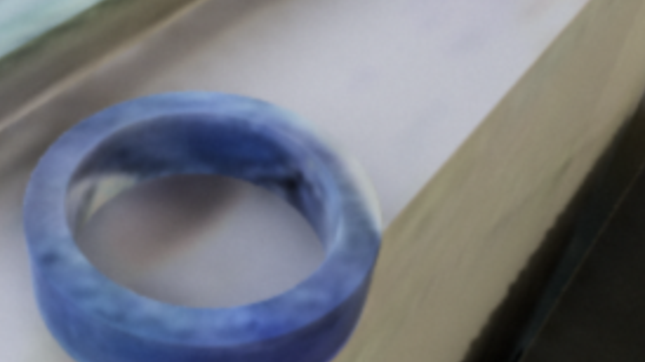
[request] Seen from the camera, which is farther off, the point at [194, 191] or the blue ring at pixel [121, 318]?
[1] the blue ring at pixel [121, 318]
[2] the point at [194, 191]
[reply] 2
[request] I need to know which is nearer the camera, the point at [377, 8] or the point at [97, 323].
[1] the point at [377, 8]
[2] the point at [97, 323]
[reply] 2
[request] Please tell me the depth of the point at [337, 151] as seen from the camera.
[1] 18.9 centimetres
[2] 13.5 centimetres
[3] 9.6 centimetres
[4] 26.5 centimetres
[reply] 4
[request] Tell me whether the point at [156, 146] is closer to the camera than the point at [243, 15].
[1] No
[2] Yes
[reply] 2
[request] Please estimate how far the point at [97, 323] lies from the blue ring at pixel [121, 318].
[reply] 0.6 centimetres
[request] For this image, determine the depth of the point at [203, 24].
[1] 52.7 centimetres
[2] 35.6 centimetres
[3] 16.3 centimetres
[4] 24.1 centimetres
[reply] 2
